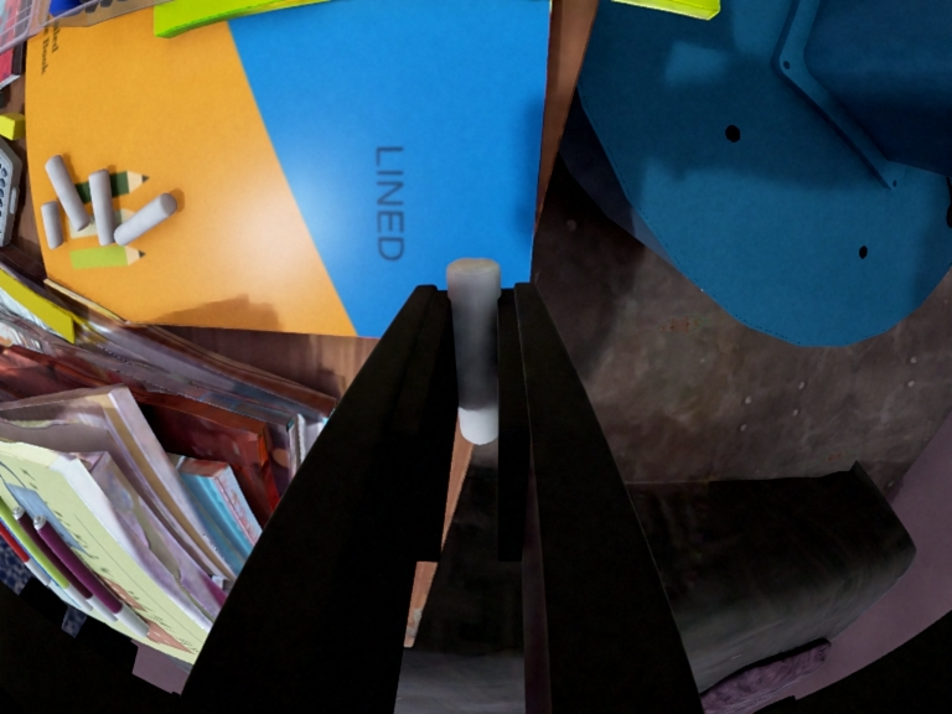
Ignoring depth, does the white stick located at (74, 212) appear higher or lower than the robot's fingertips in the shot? higher
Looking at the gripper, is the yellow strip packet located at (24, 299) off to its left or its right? left
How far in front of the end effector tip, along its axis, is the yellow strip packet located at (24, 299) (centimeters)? 4.1 centimeters
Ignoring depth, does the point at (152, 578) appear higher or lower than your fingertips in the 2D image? lower
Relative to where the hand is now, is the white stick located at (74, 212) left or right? left
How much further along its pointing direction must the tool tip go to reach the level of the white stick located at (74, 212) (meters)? 0.048 meters
